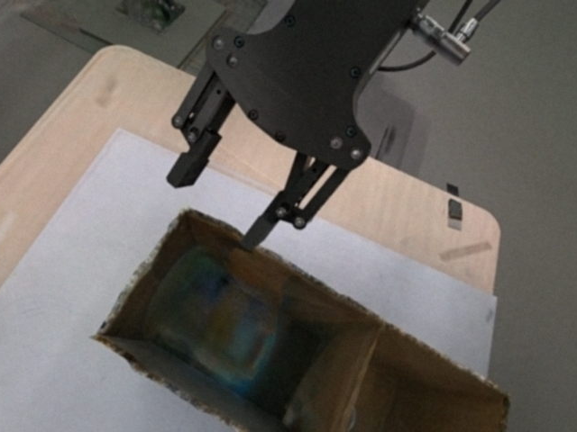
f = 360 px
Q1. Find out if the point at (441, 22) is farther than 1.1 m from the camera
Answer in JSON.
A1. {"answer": true}

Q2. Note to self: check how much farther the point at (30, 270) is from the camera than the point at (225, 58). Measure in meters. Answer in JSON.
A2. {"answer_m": 0.192}

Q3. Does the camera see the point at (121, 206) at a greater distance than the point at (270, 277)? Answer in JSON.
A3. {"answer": true}

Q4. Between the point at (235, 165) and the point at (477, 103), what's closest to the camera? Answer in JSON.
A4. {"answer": "point at (235, 165)"}

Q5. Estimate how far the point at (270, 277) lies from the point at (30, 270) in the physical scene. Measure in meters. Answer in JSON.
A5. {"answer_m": 0.245}

